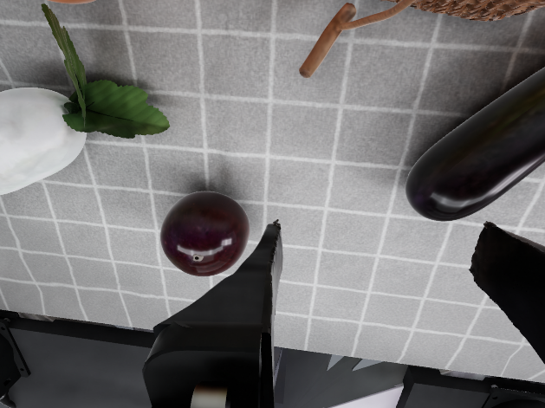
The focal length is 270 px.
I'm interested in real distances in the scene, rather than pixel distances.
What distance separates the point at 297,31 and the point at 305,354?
1.406 feet

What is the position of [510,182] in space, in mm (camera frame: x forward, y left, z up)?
(139, -128, 12)

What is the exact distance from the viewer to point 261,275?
0.078 m

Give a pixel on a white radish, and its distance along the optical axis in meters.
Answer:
(9, 134), 0.164 meters

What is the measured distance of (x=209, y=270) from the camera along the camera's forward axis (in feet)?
0.610

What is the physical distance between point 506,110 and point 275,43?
135mm

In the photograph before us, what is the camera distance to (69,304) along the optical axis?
300 mm

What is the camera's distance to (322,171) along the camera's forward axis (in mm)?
197

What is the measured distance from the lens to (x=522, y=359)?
0.254 meters

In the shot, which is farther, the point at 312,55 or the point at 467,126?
the point at 467,126

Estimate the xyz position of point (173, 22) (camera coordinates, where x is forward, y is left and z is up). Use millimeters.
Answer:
(164, 62, 115)

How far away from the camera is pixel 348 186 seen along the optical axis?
19.9 centimetres

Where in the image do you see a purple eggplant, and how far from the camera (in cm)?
(517, 145), 13.3 cm

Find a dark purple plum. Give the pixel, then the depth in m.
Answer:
(213, 222), 0.174 m

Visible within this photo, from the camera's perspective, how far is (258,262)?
8.7cm

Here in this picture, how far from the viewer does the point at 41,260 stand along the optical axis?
275 mm

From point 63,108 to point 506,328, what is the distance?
388 millimetres

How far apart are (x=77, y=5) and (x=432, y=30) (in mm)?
219

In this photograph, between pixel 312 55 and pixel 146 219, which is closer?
pixel 312 55

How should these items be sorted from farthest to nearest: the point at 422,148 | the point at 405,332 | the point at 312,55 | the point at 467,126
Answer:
the point at 405,332, the point at 422,148, the point at 467,126, the point at 312,55
